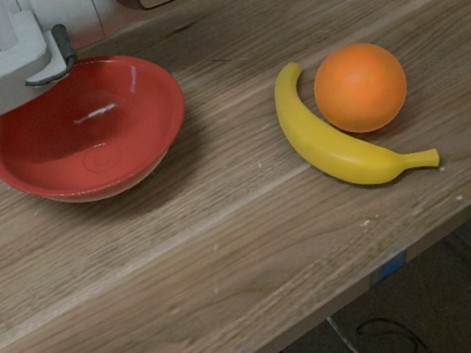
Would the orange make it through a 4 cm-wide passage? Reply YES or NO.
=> NO
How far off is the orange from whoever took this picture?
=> 51.9 cm
